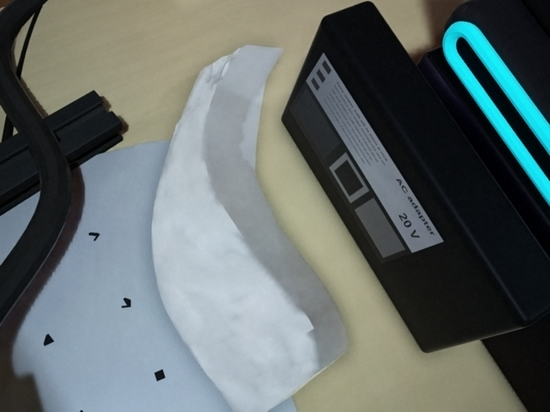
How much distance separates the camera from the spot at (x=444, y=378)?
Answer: Approximately 319 mm.
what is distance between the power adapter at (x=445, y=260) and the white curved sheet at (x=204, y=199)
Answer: Approximately 117 mm.
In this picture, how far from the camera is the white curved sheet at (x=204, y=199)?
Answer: Approximately 288 mm.
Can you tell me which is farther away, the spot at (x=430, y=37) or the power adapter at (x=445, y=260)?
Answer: The spot at (x=430, y=37).
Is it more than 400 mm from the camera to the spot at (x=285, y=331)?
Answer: No.
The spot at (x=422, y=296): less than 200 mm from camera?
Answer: No.
